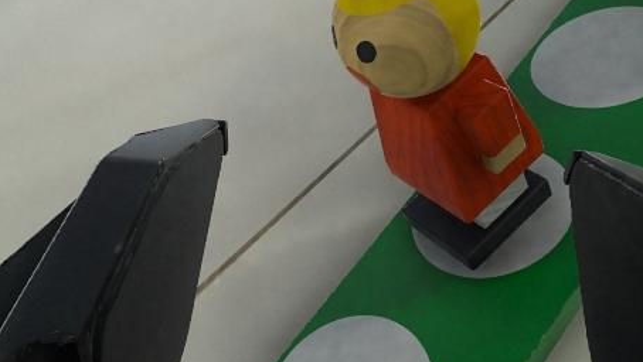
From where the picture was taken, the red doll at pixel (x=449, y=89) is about 14.1 centimeters away.
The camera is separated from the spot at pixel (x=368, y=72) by 13.4 centimeters.
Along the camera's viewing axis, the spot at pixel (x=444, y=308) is 16.6 centimeters out.
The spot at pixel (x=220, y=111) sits 28.3 centimeters from the camera.
